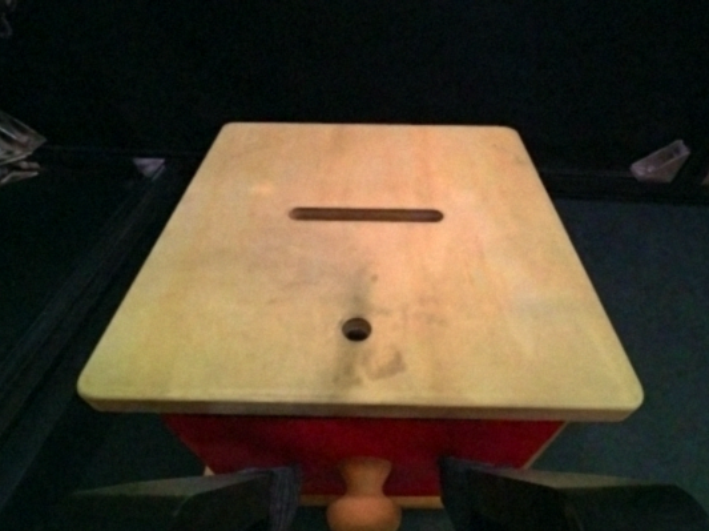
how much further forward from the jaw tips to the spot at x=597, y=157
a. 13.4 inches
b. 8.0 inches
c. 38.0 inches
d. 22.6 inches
b.
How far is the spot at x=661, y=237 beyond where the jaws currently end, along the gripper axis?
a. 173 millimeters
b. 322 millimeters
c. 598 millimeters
a.
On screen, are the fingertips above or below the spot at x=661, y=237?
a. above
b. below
b.
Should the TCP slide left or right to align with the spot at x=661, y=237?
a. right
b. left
a.
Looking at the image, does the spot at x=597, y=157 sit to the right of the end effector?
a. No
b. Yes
b.
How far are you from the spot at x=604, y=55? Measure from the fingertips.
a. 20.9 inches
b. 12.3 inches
b.
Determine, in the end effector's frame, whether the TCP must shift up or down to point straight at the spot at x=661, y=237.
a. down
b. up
b.
